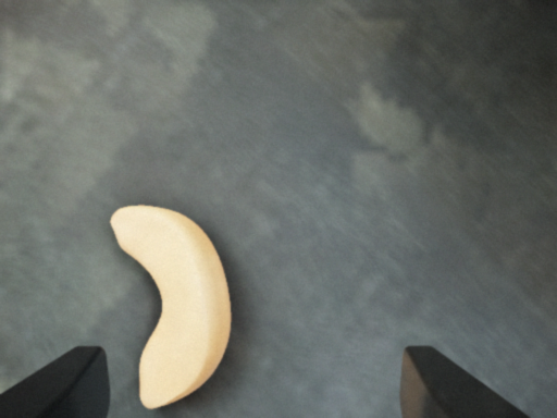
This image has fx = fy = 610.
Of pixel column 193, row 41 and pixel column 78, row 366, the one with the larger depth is pixel column 193, row 41.
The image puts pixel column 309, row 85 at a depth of 0.200 meters.
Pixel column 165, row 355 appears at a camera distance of 0.175 meters.
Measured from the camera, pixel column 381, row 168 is 0.197 meters away.
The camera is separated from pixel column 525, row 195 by 0.197 meters.
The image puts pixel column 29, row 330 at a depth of 0.188 meters.
